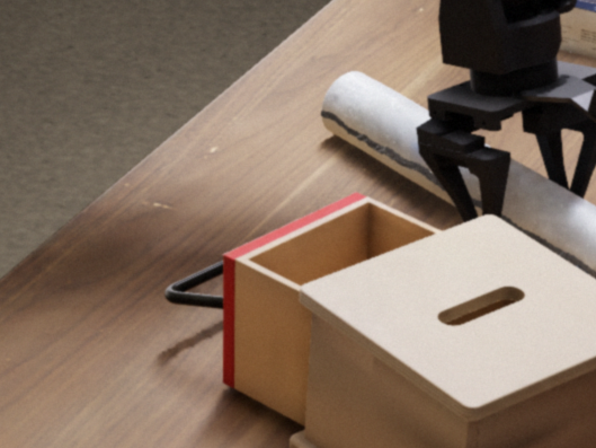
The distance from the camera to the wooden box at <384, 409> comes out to 1.60 meters.
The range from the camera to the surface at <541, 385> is 1.56 meters.
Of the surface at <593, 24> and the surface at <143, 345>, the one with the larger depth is the surface at <593, 24>.
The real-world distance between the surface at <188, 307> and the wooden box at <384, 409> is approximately 0.24 meters.
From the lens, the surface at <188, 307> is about 1.81 meters away.
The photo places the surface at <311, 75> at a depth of 2.08 meters.
